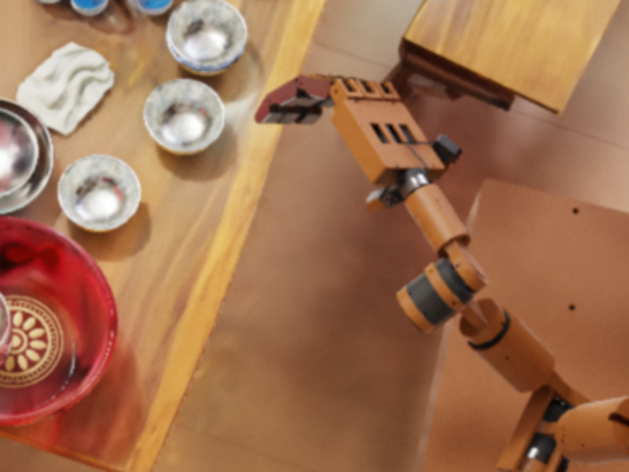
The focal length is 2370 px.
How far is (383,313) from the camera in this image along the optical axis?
4.242 metres

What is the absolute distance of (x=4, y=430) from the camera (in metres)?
3.307

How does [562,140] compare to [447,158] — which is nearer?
[447,158]

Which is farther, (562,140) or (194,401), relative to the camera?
(562,140)

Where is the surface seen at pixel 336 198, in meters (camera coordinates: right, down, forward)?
(0.040, -0.068, 4.320)

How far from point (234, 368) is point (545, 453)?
3.535ft

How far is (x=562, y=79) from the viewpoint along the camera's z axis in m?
3.907

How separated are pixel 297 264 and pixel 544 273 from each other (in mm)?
513

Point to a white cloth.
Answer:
(55,79)

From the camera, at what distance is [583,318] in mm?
3934

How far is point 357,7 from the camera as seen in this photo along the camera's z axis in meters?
4.480

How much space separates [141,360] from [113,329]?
13.3 cm

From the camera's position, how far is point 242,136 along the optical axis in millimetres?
3527

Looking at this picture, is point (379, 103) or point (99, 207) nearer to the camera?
point (379, 103)

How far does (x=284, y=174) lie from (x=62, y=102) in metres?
0.888

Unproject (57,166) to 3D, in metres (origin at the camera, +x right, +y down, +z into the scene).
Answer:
(-0.377, -0.102, 3.473)

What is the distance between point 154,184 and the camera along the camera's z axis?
348.0 centimetres

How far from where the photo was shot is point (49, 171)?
3402mm
